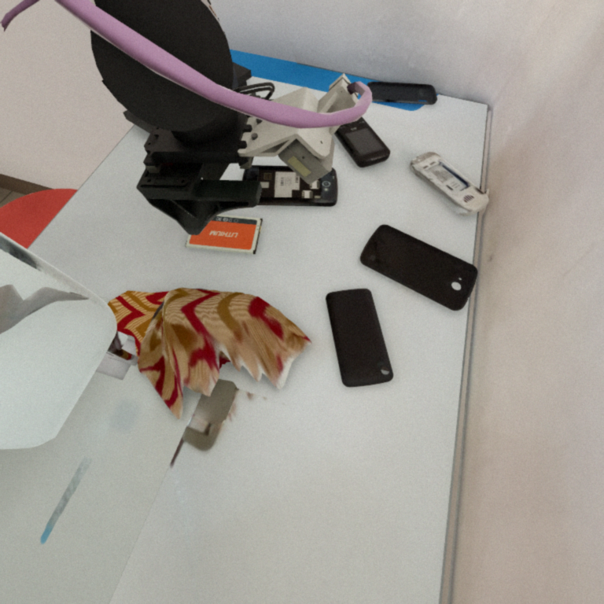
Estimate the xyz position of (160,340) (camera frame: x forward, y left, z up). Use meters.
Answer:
(0.300, 0.144, -0.039)

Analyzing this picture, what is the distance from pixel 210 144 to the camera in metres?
0.232

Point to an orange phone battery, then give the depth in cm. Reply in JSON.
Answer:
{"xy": [228, 227], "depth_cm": 37.5}

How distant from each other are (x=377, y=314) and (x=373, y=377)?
70 mm

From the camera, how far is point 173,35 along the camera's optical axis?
0.399 feet

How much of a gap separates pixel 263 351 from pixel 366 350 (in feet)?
0.351

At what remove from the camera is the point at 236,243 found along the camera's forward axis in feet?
1.195

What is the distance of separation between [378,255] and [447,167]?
18.7 cm

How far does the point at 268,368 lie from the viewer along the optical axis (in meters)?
0.285

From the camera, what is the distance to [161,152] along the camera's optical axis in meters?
0.235

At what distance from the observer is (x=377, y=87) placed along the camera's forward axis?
521mm

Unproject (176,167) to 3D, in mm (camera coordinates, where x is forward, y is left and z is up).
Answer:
(252, 108, 115)

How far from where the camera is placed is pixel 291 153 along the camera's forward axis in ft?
0.744

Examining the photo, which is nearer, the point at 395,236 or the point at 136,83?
the point at 136,83

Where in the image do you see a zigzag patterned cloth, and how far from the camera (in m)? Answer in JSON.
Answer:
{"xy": [192, 320], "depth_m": 0.276}

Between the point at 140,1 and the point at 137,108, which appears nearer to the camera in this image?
the point at 140,1

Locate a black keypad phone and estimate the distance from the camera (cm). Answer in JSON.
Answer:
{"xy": [358, 141], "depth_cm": 43.6}

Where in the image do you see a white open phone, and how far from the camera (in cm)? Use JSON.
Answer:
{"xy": [447, 178], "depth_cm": 41.8}

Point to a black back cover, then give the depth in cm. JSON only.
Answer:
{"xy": [407, 95], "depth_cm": 51.3}

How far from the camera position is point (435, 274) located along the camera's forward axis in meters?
0.354

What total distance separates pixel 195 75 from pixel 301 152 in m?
0.130

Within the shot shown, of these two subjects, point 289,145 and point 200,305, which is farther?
point 200,305
